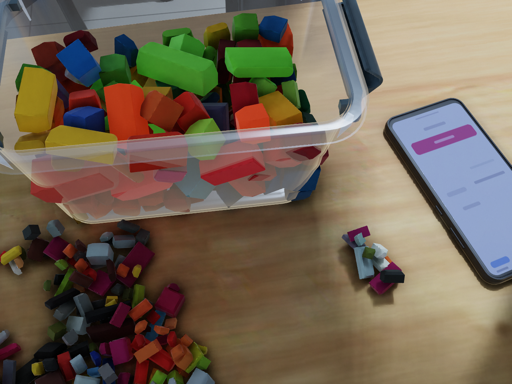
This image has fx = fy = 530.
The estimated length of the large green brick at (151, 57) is 6.4 cm.
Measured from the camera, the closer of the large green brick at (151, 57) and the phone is the large green brick.
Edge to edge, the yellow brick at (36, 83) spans 2.6 cm.
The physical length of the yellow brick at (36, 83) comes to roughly 4.4 cm.
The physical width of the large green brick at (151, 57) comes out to 2.6 cm.
